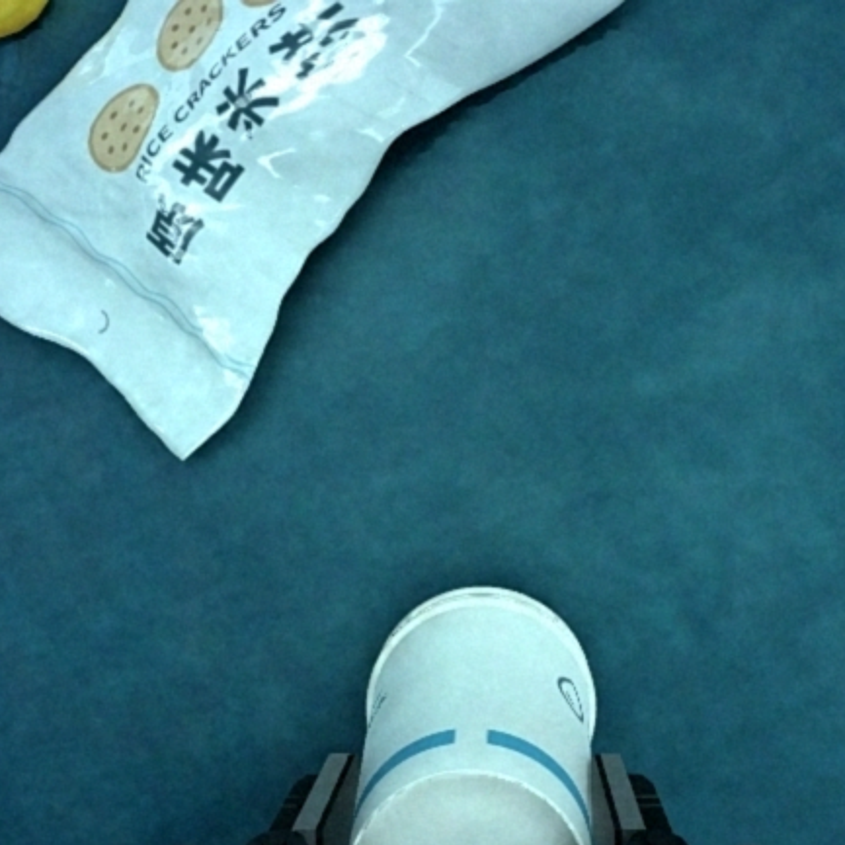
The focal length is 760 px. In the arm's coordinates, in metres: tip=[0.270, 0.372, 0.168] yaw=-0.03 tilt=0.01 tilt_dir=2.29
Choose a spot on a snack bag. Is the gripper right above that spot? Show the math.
Snack bag: at (123, 192)
Spot straight below the gripper: (484, 682)
Offset right in the picture ≈ -0.109 m
Offset up in the picture ≈ 0.163 m
Picture right, in the arm's axes = (cos(yaw), sin(yaw)) = (cos(-0.03), sin(-0.03)) = (1.000, -0.030)
Picture up, in the arm's axes = (-sin(yaw), cos(yaw)) = (0.030, 1.000)
Move = offset right * picture right + offset up * picture up = -0.109 * (1.000, -0.030) + 0.163 * (0.030, 1.000) = (-0.104, 0.166) m
Goal = tip + move = (0.270, 0.372) + (-0.104, 0.166) = (0.166, 0.538) m
Length of the move = sqrt((-0.104)^2 + 0.166^2) = 0.196 m
Lined up (within 0.02 m)? 0.196 >= 0.02, so no
